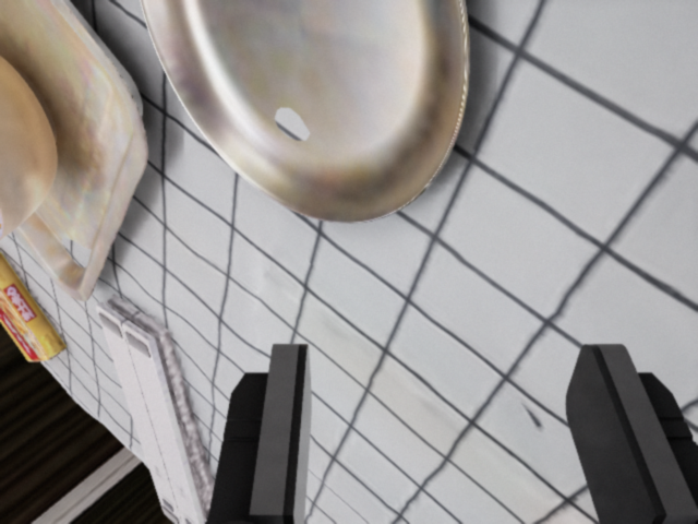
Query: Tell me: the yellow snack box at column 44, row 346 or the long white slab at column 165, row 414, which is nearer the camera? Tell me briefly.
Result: The long white slab, by the look of it.
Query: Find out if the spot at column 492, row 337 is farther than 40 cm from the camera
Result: nope
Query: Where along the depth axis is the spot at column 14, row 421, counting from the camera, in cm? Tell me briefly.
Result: About 115.3 cm.
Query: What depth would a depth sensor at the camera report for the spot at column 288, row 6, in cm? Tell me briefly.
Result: 22.3 cm from the camera.
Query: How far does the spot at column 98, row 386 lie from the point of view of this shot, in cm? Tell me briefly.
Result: 62.9 cm.
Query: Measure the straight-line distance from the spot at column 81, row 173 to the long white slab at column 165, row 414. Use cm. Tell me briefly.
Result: Straight line: 18.6 cm.
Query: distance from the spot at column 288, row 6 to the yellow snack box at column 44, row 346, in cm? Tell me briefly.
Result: Looks like 49.7 cm.
